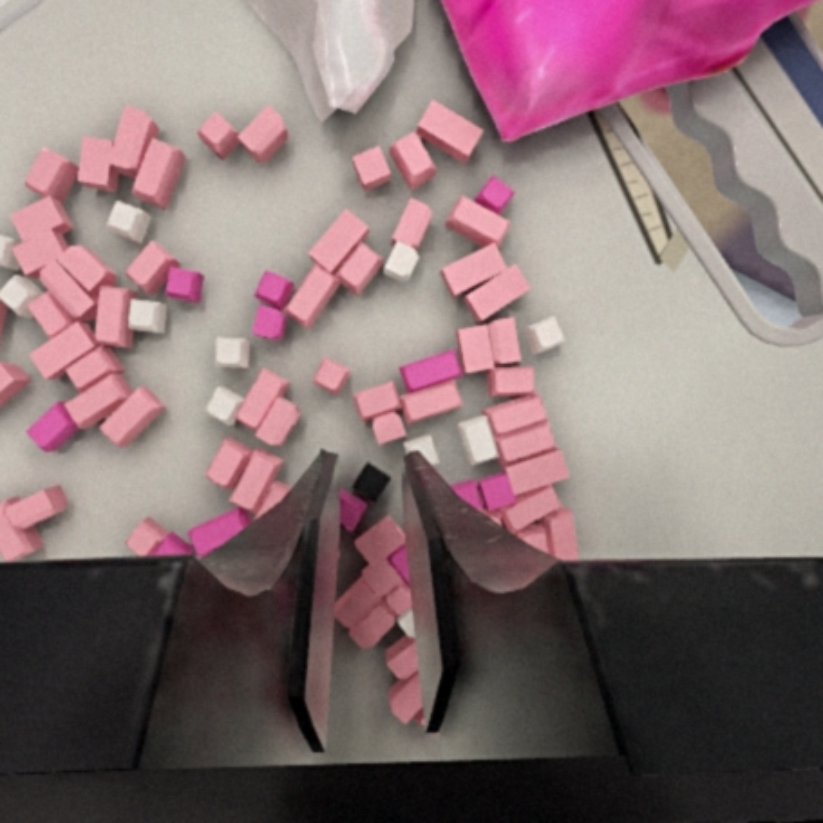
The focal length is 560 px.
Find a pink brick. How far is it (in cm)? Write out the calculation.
Position in the image: (315, 301)
Opposite edges: (296, 320), (329, 271)
Span in the image = √((329 − 296)² + (320 − 271)²) = 59 px
Actual span ≈ 1.6 cm
Depth = focal length × actual span ÷ span in the image = 560 × 1.6 ÷ 59 = 15.2 cm
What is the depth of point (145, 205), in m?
0.16
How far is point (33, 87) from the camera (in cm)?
16.1
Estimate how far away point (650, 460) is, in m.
0.17
